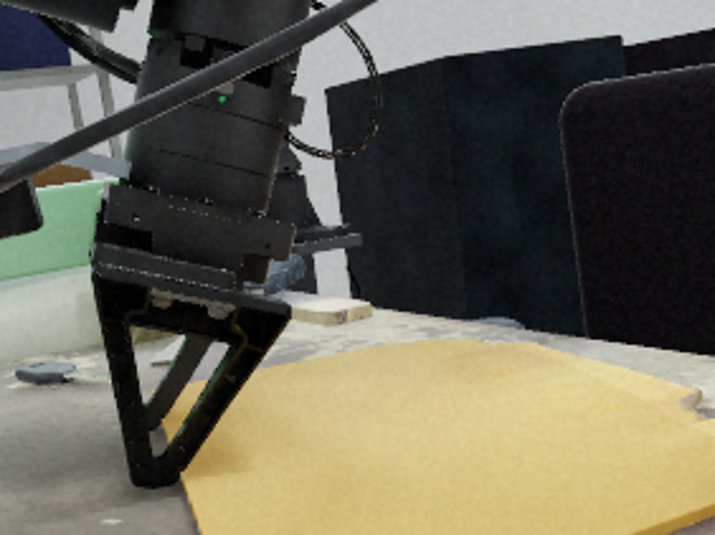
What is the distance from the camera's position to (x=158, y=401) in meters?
0.449

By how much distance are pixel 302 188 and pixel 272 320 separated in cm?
84.5

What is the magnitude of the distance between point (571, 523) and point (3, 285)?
1.674ft

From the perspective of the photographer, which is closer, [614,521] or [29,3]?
[614,521]

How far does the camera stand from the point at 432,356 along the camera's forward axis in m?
0.510

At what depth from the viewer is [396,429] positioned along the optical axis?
0.388 m

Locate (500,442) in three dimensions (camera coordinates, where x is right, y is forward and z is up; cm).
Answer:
(4.9, 35.7, -6.0)

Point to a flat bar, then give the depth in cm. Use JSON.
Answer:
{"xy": [330, 318], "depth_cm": 65.7}

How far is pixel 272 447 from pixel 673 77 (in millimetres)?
1009

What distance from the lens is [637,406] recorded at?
37.9 cm

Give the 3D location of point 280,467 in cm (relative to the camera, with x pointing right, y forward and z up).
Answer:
(-2.7, 35.9, -6.9)

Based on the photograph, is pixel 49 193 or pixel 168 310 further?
pixel 49 193

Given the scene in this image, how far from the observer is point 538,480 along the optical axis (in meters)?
0.314

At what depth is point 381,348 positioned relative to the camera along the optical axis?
1.783ft

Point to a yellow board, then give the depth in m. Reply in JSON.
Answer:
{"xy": [295, 526], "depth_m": 0.300}

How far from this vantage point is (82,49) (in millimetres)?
441

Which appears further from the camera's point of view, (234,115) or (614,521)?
(234,115)

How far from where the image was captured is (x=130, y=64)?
42.5 centimetres

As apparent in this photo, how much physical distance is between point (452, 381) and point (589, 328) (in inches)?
35.99
